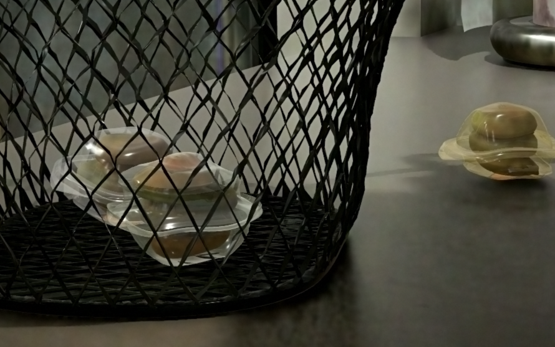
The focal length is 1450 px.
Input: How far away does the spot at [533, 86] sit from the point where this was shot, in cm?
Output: About 83.0 centimeters
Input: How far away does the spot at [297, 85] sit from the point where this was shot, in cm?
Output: About 85.9 centimeters
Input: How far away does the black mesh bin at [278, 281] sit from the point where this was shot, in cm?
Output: About 38.9 centimeters
